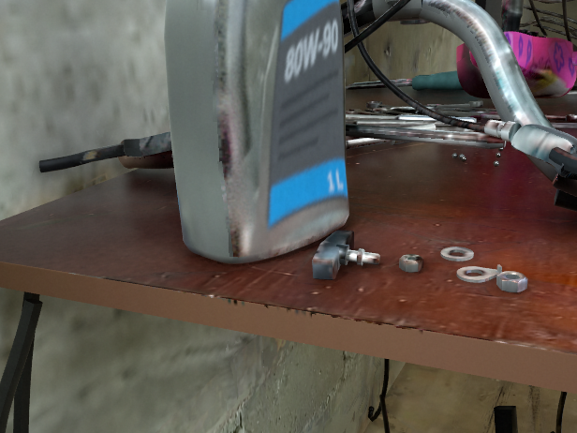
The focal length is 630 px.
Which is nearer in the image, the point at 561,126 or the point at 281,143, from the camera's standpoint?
the point at 281,143

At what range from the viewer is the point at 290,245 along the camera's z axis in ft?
1.160

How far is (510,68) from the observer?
375 mm

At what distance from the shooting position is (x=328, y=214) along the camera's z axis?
0.373m

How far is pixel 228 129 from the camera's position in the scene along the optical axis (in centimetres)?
31.6

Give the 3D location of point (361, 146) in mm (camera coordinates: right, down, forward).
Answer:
(69, -66, 597)

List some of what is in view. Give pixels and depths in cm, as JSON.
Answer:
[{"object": "grey oil bottle", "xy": [271, 126], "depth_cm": 33.0}, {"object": "teal screwdriver", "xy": [426, 82], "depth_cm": 97.8}, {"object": "upturned pink bicycle", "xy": [505, 66], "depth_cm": 37.6}, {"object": "tab washer", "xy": [462, 275], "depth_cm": 31.0}]

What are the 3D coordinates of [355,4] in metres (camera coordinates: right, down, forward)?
(0.046, -0.145, 0.431)

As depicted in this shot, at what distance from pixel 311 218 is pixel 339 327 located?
0.307 ft

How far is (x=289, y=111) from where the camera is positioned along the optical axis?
13.32 inches

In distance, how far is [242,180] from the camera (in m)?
0.326

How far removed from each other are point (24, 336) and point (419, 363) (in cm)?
26.0

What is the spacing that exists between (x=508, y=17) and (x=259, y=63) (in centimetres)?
49.5

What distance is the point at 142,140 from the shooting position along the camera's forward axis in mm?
468

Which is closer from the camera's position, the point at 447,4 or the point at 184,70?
the point at 184,70

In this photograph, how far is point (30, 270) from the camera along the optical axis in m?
0.365

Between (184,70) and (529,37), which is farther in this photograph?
(529,37)

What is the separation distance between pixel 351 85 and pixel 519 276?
2.575 ft
